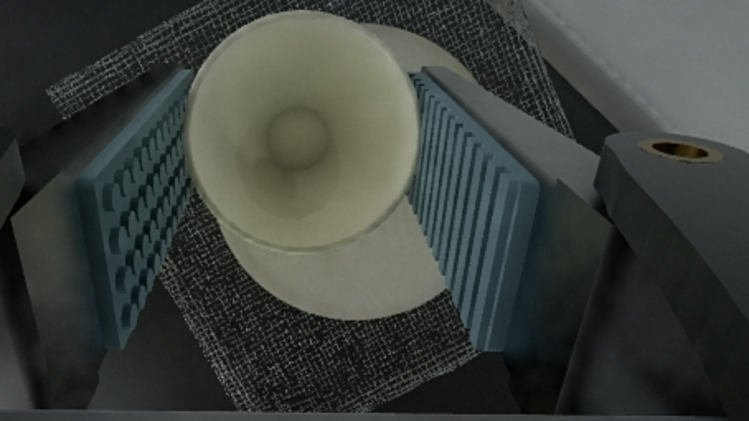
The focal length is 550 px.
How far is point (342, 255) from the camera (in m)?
0.195
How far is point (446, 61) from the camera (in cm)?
18.5
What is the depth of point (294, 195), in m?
0.132
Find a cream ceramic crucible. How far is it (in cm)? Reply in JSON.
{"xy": [279, 118], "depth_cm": 13.7}
